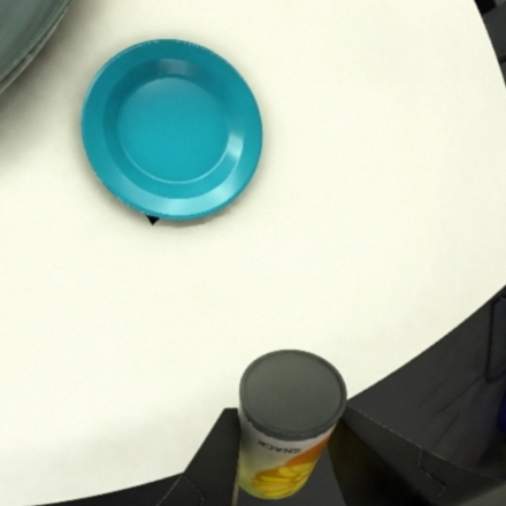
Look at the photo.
Set the gripper width for the small blue plate: how wide is it?
Approximately 99 millimetres.
Please report the distance between the lens and the small toy can.
Close to 75 millimetres.
Estimate the camera's range to the small blue plate.
Close to 193 millimetres.
